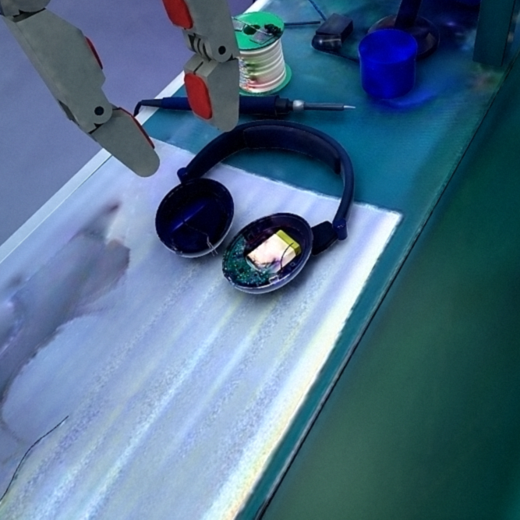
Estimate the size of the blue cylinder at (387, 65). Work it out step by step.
Physical span ≈ 7.4 cm
Edge pixels: (387, 28), (387, 98)
Apparent span = 98 - 28 = 70 px
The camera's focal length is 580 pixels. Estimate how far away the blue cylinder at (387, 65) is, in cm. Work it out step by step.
Depth = focal length × physical span / apparent span = 580 × 7.4 / 70 = 61.3 cm
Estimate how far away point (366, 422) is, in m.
0.407
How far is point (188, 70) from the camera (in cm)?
41.4
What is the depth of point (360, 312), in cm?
45.8
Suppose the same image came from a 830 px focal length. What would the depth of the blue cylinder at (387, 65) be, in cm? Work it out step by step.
Depth = focal length × physical span / apparent span = 830 × 7.4 / 70 = 87.7 cm
